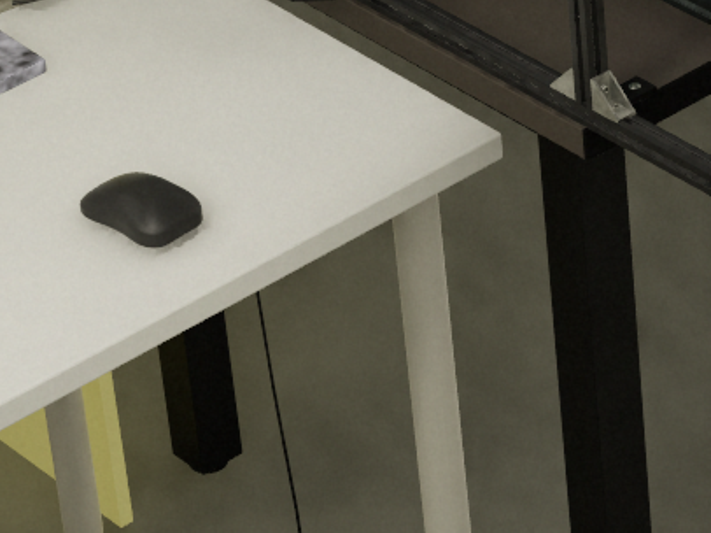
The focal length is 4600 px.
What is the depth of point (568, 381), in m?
3.83
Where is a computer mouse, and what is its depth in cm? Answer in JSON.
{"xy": [137, 202], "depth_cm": 353.8}
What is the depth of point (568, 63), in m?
3.66
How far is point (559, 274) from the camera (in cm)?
377.5
